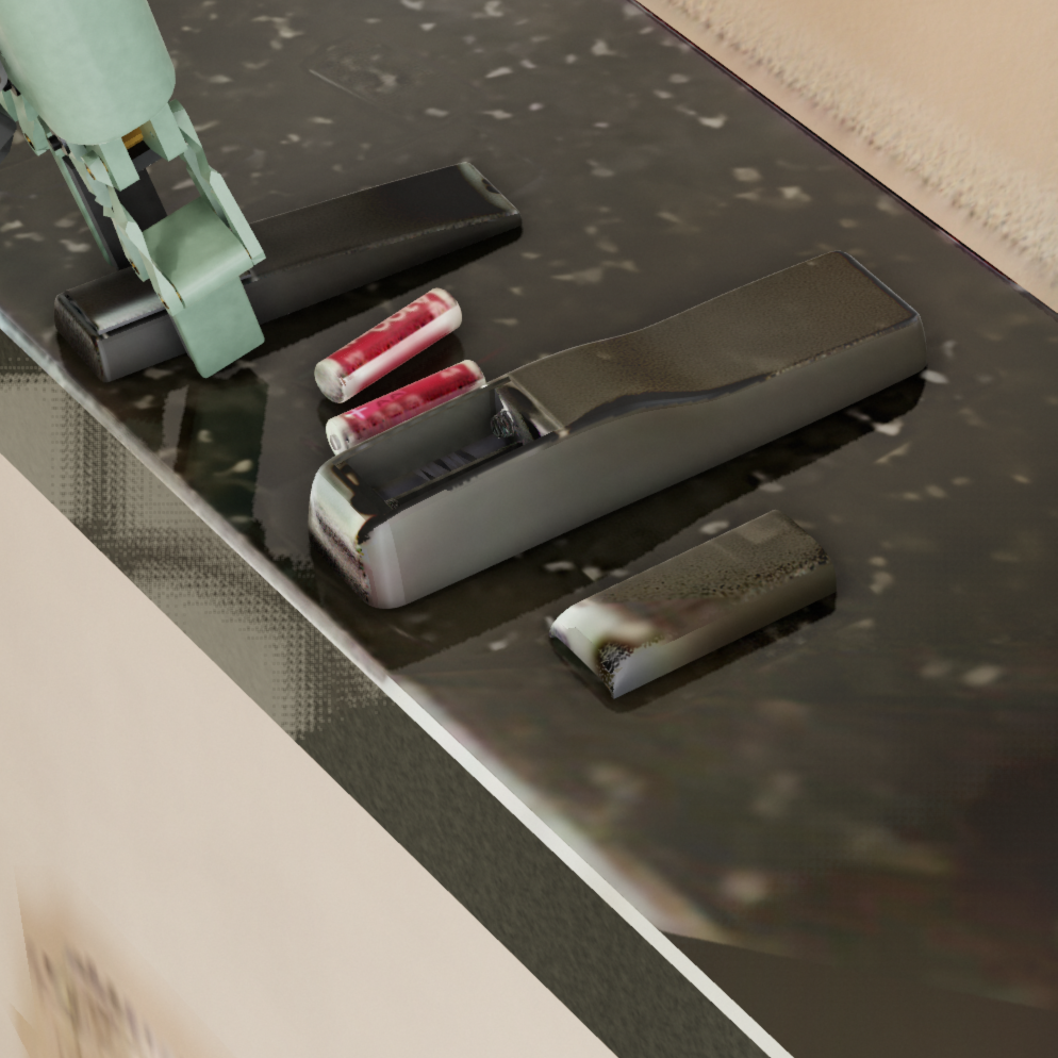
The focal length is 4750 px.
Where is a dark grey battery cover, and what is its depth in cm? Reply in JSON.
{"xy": [622, 621], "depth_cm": 135.3}
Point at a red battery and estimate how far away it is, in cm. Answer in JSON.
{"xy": [382, 339], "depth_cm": 145.4}
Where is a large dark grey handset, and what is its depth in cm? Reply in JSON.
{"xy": [426, 486], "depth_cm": 139.2}
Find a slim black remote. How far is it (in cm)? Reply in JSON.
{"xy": [340, 231], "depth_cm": 149.7}
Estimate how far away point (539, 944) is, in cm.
134.2
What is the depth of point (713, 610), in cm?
135.6
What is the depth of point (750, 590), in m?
1.362
